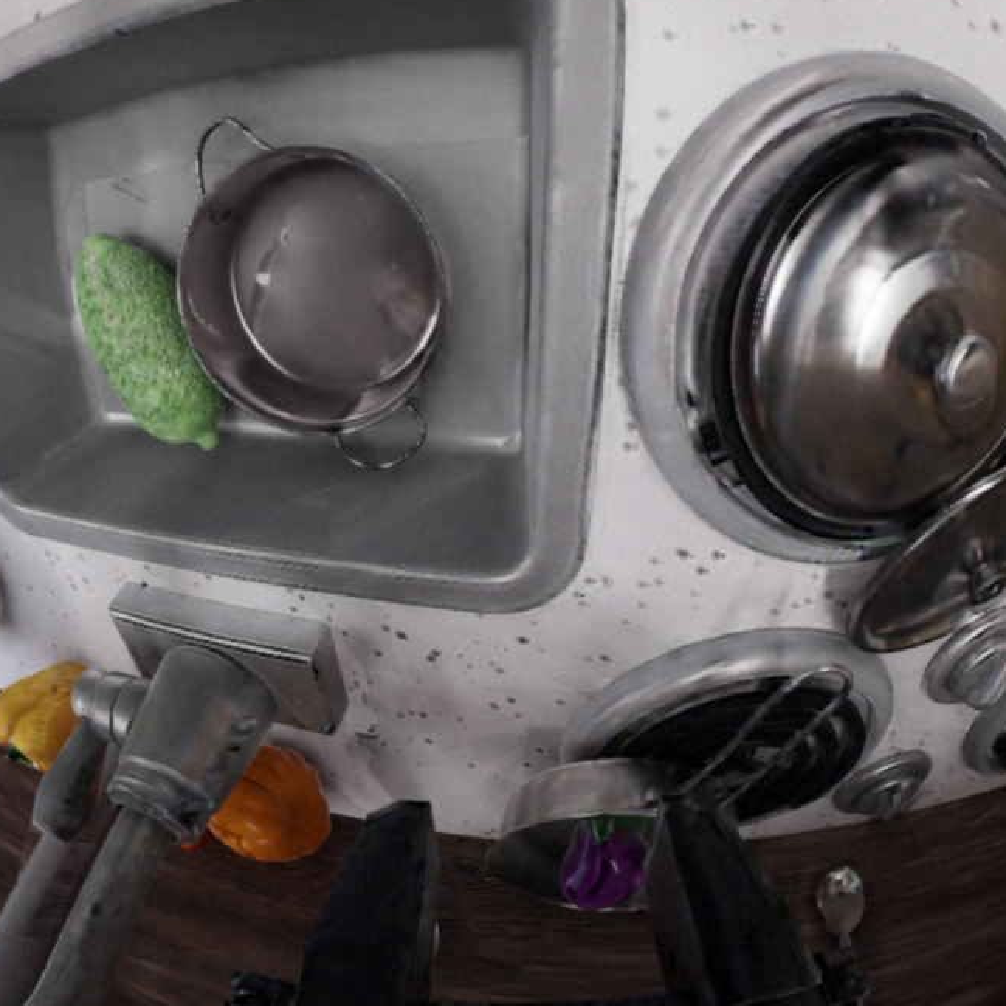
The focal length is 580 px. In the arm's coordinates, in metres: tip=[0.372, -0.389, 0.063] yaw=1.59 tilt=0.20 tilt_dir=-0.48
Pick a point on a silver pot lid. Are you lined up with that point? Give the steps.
Silver pot lid: at (924, 256)
Spot straight below the gripper: (556, 592)
Gap right in the picture ~ 0.066 m
Gap up in the picture ~ 0.102 m
Picture right, in the arm's axes = (cos(yaw), sin(yaw)) = (cos(1.59), sin(1.59)) = (-0.019, 1.000)
Picture up, in the arm's axes = (-sin(yaw), cos(yaw)) = (-1.000, -0.019)
Move = gap right * picture right + gap up * picture up = 0.066 * (-0.019, 1.000) + 0.102 * (-1.000, -0.019) = (-0.103, 0.064) m
New position = tip + move = (0.372, -0.389) + (-0.103, 0.064) = (0.269, -0.325) m
Distance to move = sqrt((-0.103)**2 + 0.064**2) = 0.121 m
Lined up (within 0.02 m)? 0.121 >= 0.02, so no
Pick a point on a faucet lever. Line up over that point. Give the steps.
Faucet lever: at (75, 802)
Spot straight below the gripper: (556, 592)
Gap right in the picture ~ -0.151 m
Gap up in the picture ~ -0.060 m
Picture right, in the arm's axes = (cos(yaw), sin(yaw)) = (cos(1.59), sin(1.59)) = (-0.019, 1.000)
Picture up, in the arm's axes = (-sin(yaw), cos(yaw)) = (-1.000, -0.019)
Move = gap right * picture right + gap up * picture up = -0.151 * (-0.019, 1.000) + (-0.060) * (-1.000, -0.019) = (0.063, -0.150) m
New position = tip + move = (0.372, -0.389) + (0.063, -0.150) = (0.435, -0.539) m
Distance to move = sqrt(0.063**2 + (-0.150)**2) = 0.163 m
Lined up already (within 0.02 m)? 0.163 >= 0.02, so no
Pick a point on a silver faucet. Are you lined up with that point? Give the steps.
Silver faucet: at (188, 747)
Spot straight below the gripper: (556, 592)
Gap right in the picture ~ -0.106 m
Gap up in the picture ~ -0.039 m
Picture right, in the arm's axes = (cos(yaw), sin(yaw)) = (cos(1.59), sin(1.59)) = (-0.019, 1.000)
Picture up, in the arm's axes = (-sin(yaw), cos(yaw)) = (-1.000, -0.019)
Move = gap right * picture right + gap up * picture up = -0.106 * (-0.019, 1.000) + (-0.039) * (-1.000, -0.019) = (0.041, -0.105) m
New position = tip + move = (0.372, -0.389) + (0.041, -0.105) = (0.413, -0.494) m
Distance to move = sqrt(0.041**2 + (-0.105)**2) = 0.113 m
Lined up (within 0.02 m)? 0.113 >= 0.02, so no
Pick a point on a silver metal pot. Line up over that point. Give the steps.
Silver metal pot: at (323, 329)
Spot straight below the gripper: (556, 592)
Gap right in the picture ~ -0.088 m
Gap up in the picture ~ 0.054 m
Picture right, in the arm's axes = (cos(yaw), sin(yaw)) = (cos(1.59), sin(1.59)) = (-0.019, 1.000)
Picture up, in the arm's axes = (-sin(yaw), cos(yaw)) = (-1.000, -0.019)
Move = gap right * picture right + gap up * picture up = -0.088 * (-0.019, 1.000) + 0.054 * (-1.000, -0.019) = (-0.052, -0.089) m
New position = tip + move = (0.372, -0.389) + (-0.052, -0.089) = (0.320, -0.478) m
Distance to move = sqrt((-0.052)**2 + (-0.089)**2) = 0.103 m
Lined up already (within 0.02 m)? 0.103 >= 0.02, so no
